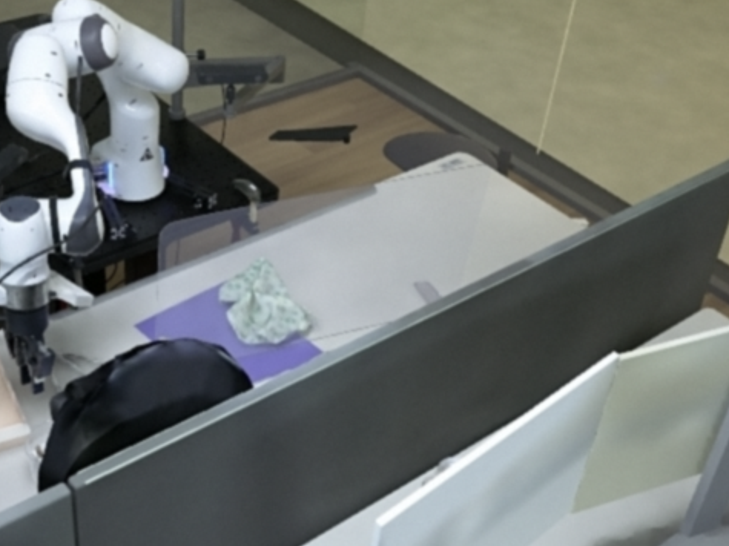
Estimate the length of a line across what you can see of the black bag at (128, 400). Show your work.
Physical size ≈ 29.6 cm
Edges: (46, 444), (226, 349)
Apparent size = √((226 - 46)² + (444 - 349)²) = 204 px
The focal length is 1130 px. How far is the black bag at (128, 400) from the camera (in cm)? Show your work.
Distance = focal length × physical size / apparent size = 1130 × 29.6 / 204 = 164.0 cm
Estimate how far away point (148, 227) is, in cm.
259.9
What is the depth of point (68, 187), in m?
2.704
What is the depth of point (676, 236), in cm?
231.9
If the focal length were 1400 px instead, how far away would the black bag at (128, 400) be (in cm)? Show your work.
Distance = focal length × physical size / apparent size = 1400 × 29.6 / 204 = 203.1 cm
